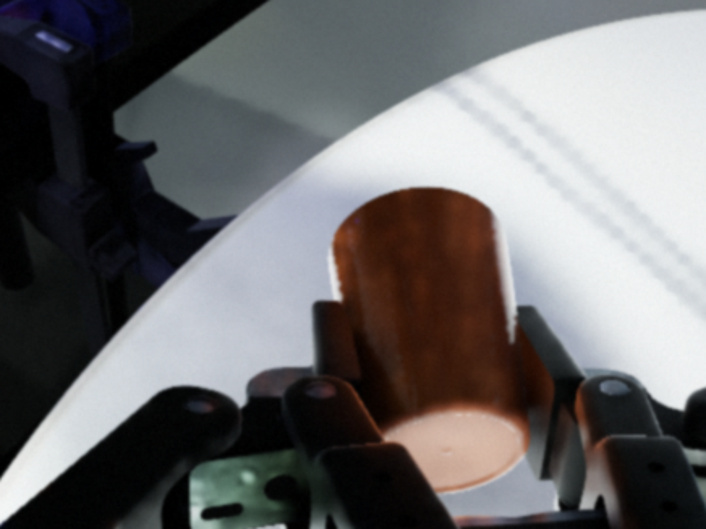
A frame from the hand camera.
pixel (449, 97) vs pixel (182, 497) farther	Pixel (449, 97)
viewer distance to pixel (680, 135)	30.4 cm
closer to camera (pixel (497, 228) vs pixel (455, 0))	Pixel (497, 228)
viewer distance to pixel (135, 50)	37.4 cm
distance from camera to pixel (582, 292)	24.2 cm
